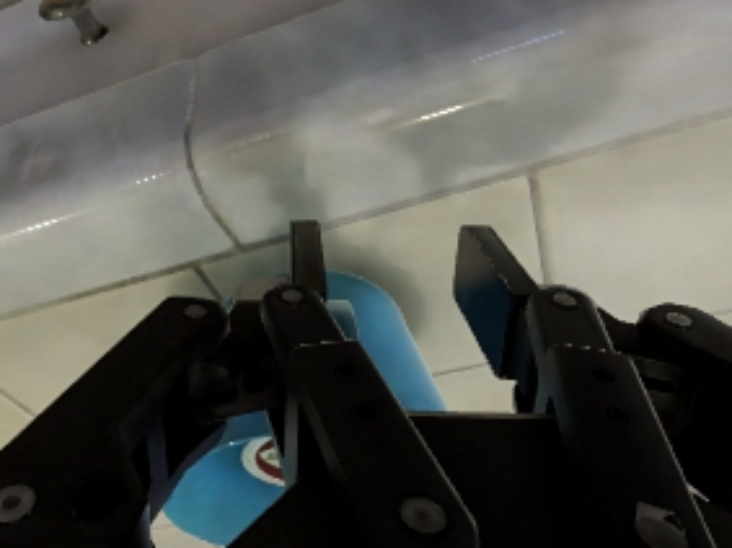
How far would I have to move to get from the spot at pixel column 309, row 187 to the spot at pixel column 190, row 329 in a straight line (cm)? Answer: Around 8.4 centimeters, point to point.
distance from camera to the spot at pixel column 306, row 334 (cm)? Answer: The camera is 11.1 centimeters from the spot at pixel column 306, row 334.
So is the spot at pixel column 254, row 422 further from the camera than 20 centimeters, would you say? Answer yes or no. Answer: No.
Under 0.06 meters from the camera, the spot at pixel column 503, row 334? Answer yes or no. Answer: No.
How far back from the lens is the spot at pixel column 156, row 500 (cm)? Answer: I'd estimate 10.6 centimeters.
